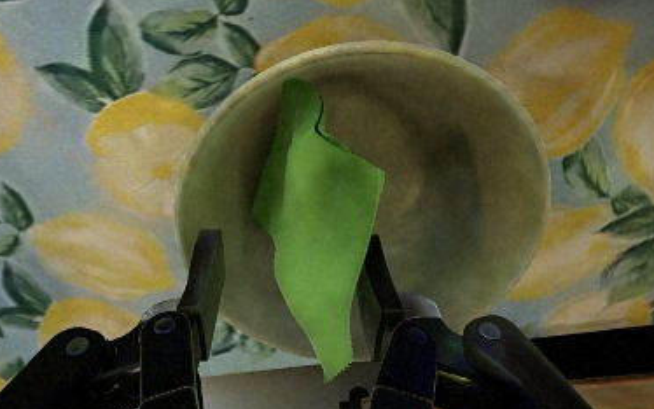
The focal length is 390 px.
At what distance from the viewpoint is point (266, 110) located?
17.7 cm

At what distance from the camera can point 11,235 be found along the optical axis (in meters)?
0.22

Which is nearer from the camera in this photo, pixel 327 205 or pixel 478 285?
pixel 327 205

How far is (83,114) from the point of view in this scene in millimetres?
186

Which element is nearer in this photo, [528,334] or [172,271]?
[172,271]

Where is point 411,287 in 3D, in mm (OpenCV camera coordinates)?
(41, 41, 210)

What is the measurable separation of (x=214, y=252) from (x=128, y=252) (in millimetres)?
135

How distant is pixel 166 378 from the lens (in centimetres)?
8.6

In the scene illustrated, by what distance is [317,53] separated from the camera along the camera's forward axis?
4.72 inches

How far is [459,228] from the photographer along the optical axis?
202 mm

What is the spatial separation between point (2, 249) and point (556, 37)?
0.32 m

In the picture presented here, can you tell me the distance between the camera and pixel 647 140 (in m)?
0.22

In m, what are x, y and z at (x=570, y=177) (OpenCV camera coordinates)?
(0.127, -0.016, 0.222)

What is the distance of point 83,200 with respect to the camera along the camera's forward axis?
0.695ft

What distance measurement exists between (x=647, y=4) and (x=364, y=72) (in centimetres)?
13.4

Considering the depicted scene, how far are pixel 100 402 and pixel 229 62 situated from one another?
0.15 m

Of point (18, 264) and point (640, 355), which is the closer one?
point (18, 264)
